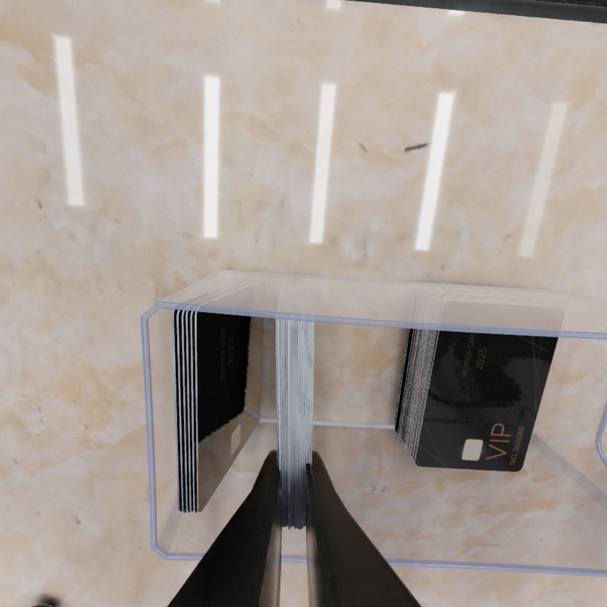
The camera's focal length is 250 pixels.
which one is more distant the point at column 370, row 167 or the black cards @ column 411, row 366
the black cards @ column 411, row 366

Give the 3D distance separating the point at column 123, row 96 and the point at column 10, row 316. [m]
roughly 0.134 m

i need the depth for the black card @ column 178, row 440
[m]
roughly 0.098 m

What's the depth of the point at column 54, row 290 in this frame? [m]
roughly 0.130 m

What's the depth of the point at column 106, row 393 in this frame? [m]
roughly 0.152 m

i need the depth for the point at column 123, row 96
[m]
roughly 0.103 m

